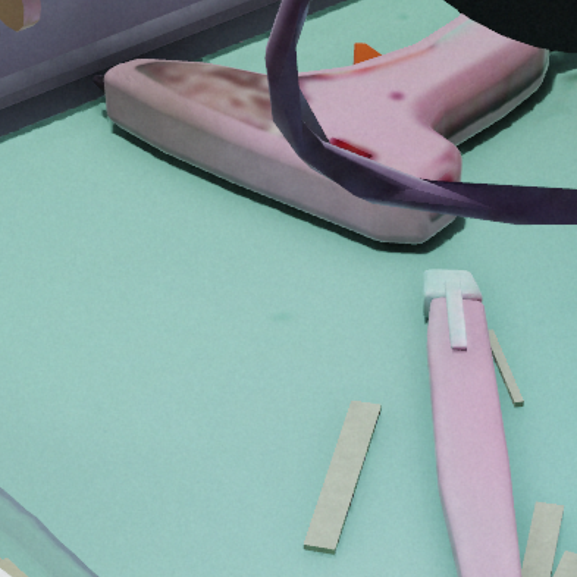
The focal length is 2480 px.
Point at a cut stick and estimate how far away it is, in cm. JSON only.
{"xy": [325, 536], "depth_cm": 65.2}
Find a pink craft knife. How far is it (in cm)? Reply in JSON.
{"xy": [463, 391], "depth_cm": 67.8}
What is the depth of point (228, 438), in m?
0.69
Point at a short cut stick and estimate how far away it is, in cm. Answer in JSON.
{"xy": [571, 570], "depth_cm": 63.9}
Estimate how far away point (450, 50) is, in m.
0.76
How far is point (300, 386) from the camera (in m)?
0.70
